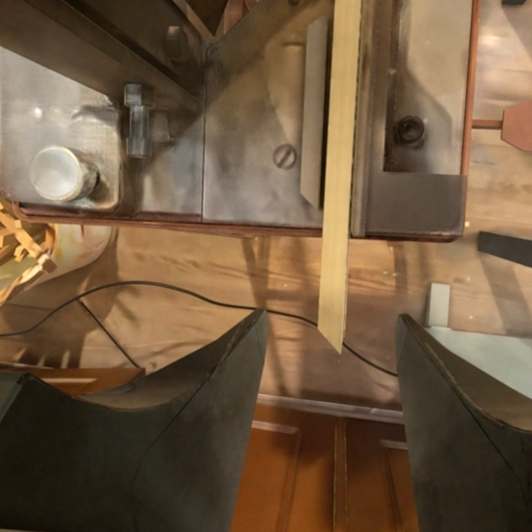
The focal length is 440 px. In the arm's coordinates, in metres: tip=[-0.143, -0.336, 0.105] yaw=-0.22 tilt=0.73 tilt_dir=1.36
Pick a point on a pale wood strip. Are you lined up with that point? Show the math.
Pale wood strip: at (348, 0)
Spot straight below the gripper: (332, 284)
Offset right in the picture ~ 0.003 m
Offset up in the picture ~ 0.116 m
Picture right, in the arm's axes = (cos(yaw), sin(yaw)) = (cos(-0.22), sin(-0.22)) = (0.976, -0.218)
Picture up, in the arm's axes = (-sin(yaw), cos(yaw)) = (0.218, 0.976)
Move = offset right * picture right + offset up * picture up = 0.003 * (0.976, -0.218) + 0.116 * (0.218, 0.976) = (0.028, 0.113) m
Goal = tip + move = (-0.143, -0.336) + (0.028, 0.113) = (-0.115, -0.223) m
Distance to move = sqrt(0.028**2 + 0.113**2) = 0.116 m
Lined up (within 0.02 m)? 0.116 >= 0.02, so no
